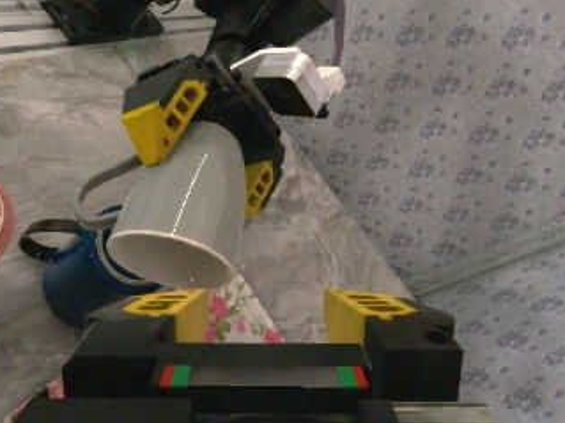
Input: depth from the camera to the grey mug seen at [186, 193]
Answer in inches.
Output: 9.4 inches
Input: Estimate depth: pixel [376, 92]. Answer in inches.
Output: 31.1 inches
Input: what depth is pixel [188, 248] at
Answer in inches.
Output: 11.9 inches
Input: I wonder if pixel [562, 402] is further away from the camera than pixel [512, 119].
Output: no
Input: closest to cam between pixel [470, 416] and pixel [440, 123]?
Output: pixel [470, 416]
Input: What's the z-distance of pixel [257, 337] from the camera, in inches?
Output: 20.0 inches
